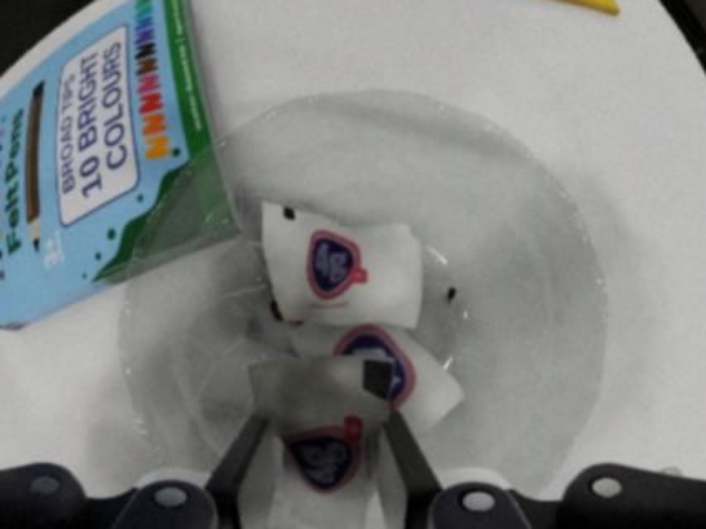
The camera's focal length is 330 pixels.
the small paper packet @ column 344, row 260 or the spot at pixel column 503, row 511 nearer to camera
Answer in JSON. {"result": "spot at pixel column 503, row 511"}
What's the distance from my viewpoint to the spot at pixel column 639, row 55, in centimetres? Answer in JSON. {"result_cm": 13.2}
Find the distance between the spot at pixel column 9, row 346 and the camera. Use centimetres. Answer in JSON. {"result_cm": 11.6}
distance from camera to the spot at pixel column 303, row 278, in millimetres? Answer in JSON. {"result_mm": 99}
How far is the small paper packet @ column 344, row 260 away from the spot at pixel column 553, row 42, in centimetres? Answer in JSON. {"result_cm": 17.1}
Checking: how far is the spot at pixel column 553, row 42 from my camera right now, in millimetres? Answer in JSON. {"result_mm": 130}
